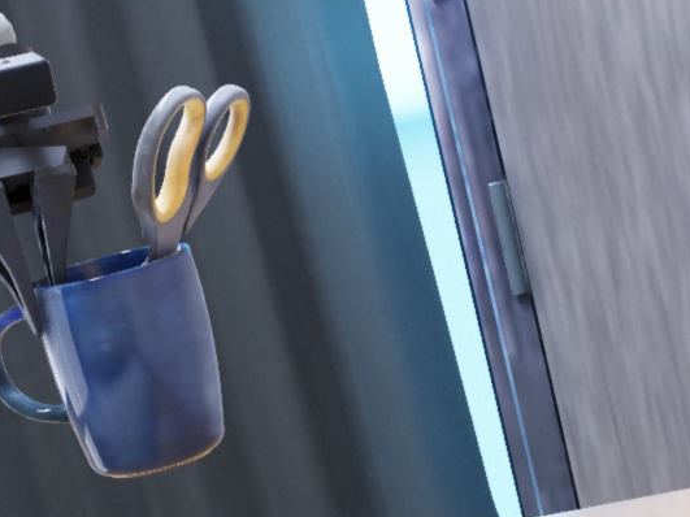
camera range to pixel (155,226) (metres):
1.3
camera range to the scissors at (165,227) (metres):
1.3
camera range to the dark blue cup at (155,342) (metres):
1.3
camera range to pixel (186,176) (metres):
1.3
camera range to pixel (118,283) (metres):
1.3
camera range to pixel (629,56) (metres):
2.8
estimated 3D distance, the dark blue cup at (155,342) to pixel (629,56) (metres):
1.6
